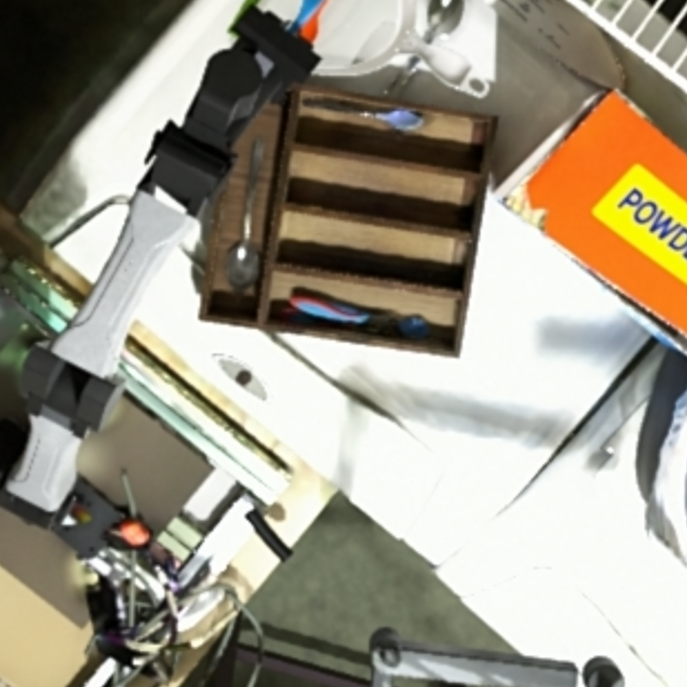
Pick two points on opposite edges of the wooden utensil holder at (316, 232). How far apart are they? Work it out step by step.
Actual span ≈ 29.2 cm
Opposite edges: (328, 339), (367, 95)
Span in pixels = √((367 - 328)² + (339 - 95)²) = 247 px
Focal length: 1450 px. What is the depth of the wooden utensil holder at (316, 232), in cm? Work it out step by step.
Distance from the camera = focal length · actual span / span in pixels = 1450 · 29.2 / 247 = 171.4 cm
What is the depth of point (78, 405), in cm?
143.1
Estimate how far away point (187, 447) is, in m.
1.811
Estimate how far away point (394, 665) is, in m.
1.375
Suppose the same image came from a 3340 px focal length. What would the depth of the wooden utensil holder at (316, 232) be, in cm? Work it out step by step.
Distance from the camera = focal length · actual span / span in pixels = 3340 · 29.2 / 247 = 394.9 cm
